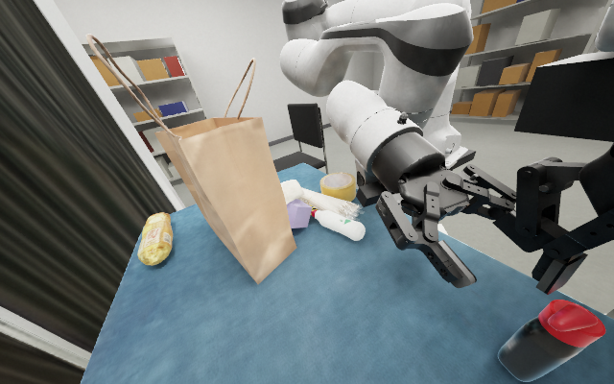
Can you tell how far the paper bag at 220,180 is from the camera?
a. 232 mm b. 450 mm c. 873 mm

a.

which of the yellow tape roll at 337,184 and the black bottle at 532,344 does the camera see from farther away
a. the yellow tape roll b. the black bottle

a.

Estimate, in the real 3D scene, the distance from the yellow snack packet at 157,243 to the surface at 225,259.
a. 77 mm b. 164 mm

b.

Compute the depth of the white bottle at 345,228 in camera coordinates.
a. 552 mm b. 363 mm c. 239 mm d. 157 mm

b.

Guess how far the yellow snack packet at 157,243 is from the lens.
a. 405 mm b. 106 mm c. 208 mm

a.

